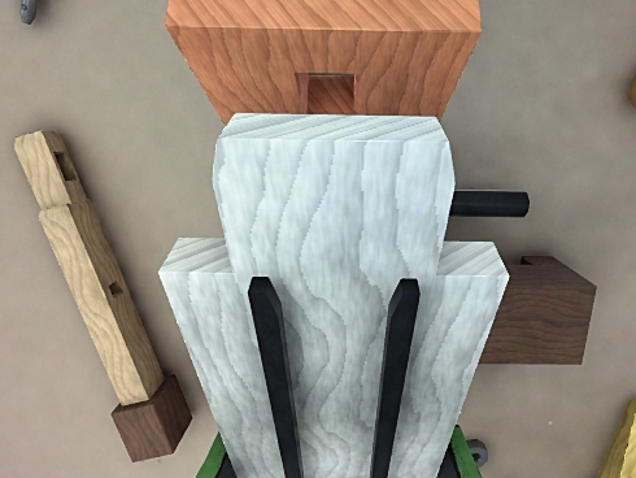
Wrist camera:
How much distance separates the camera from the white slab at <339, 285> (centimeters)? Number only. 8.3
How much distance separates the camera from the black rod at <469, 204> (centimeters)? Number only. 20.4
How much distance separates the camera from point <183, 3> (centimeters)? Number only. 8.0
